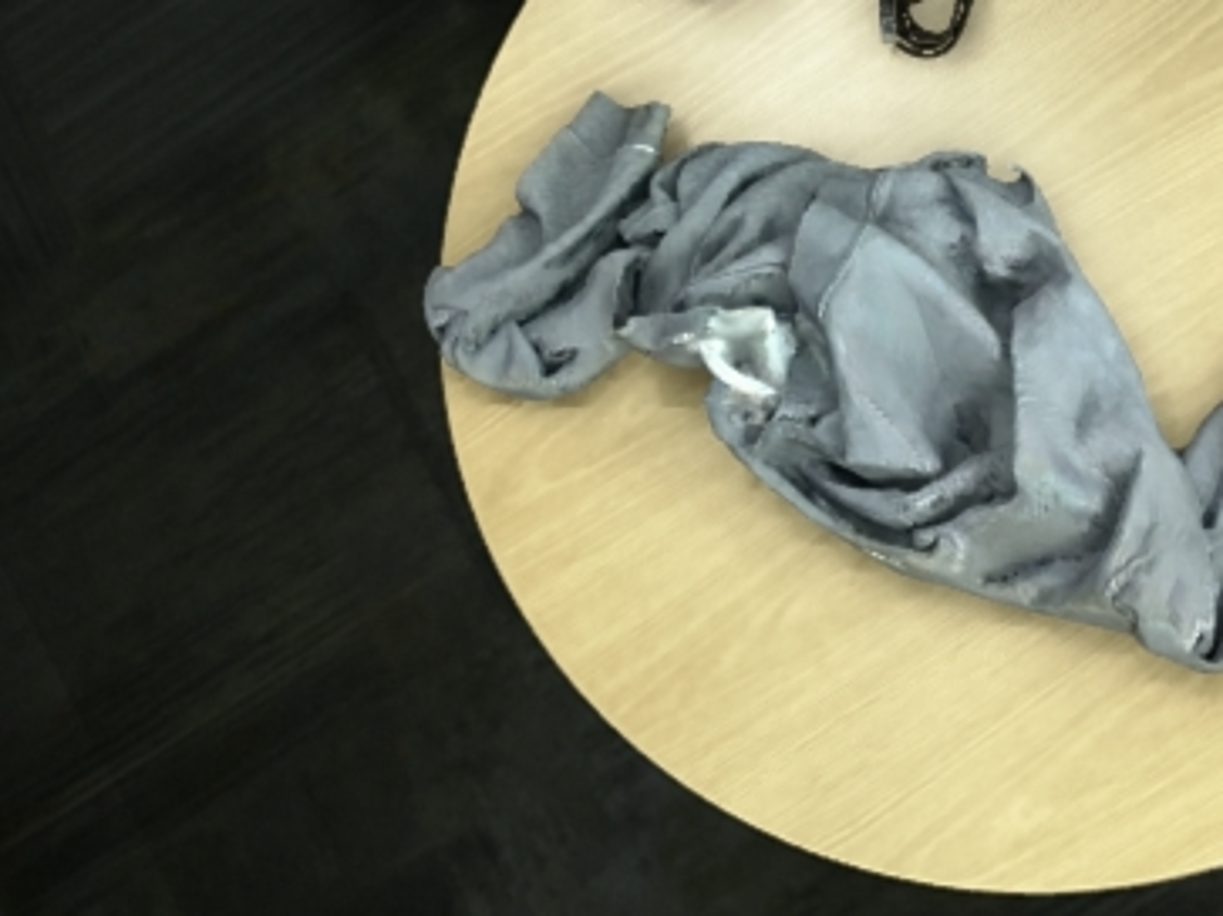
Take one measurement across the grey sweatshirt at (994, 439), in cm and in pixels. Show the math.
Actual size ~ 28.7 cm
Endpoints: (962, 592), (1046, 198)
Size in pixels = sqrt((1046 - 962)**2 + (592 - 198)**2) = 403 px
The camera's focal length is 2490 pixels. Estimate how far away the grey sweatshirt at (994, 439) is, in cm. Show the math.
Depth = focal length * actual size / size in pixels = 2490 * 28.7 / 403 = 177.3 cm
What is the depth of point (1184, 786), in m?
1.69
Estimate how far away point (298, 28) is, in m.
2.88
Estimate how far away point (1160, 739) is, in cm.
170.4
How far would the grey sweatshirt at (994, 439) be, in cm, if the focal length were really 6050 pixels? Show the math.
Depth = focal length * actual size / size in pixels = 6050 * 28.7 / 403 = 430.9 cm
